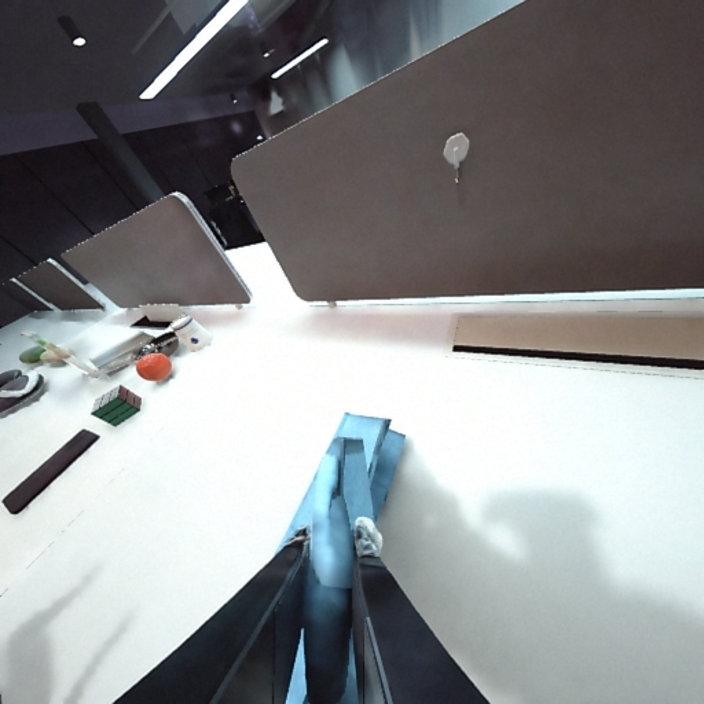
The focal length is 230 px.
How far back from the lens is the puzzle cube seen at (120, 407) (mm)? 531 mm
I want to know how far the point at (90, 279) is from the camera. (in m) 1.222 m
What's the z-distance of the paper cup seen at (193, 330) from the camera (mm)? 665 mm
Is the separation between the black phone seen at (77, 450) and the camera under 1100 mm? yes
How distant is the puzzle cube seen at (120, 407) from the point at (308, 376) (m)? 0.453 m
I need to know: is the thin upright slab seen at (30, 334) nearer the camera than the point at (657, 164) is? no
